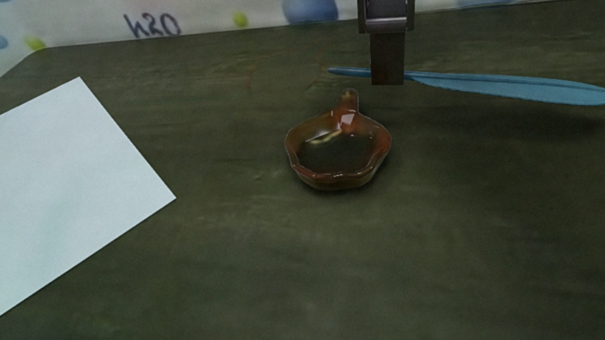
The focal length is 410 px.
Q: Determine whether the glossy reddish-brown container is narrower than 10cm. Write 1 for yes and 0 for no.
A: 1
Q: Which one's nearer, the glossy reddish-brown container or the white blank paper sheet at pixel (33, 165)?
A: glossy reddish-brown container
